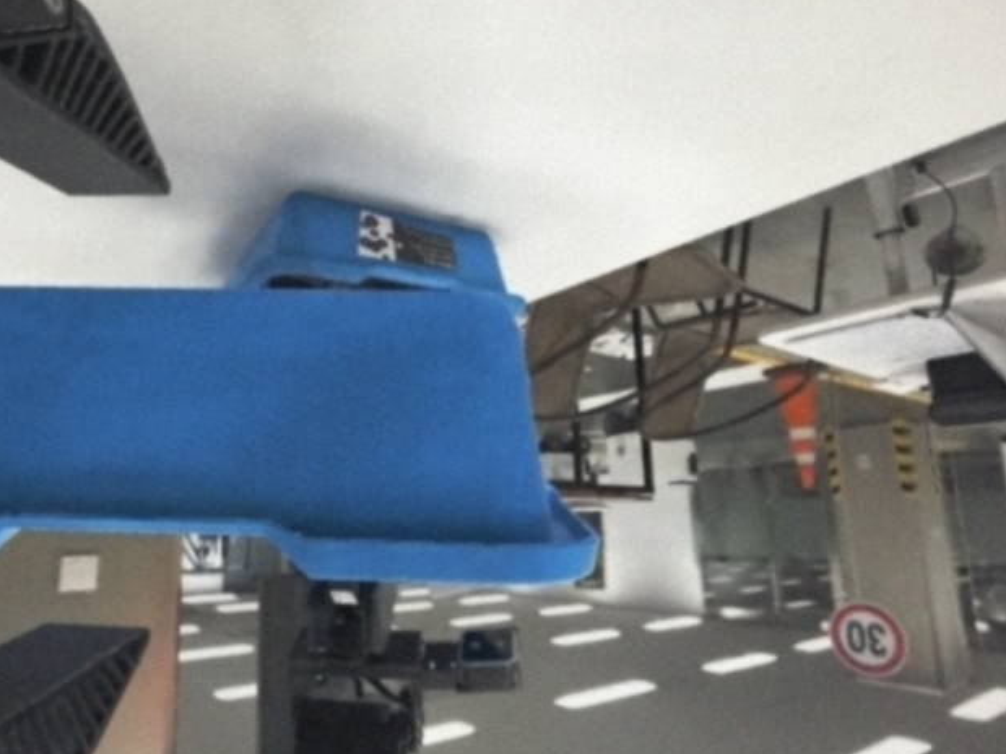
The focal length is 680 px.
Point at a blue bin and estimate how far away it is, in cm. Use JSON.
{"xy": [368, 239], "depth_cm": 54.2}
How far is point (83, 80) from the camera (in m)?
0.129
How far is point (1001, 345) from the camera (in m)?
1.160
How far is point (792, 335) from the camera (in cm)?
119.9
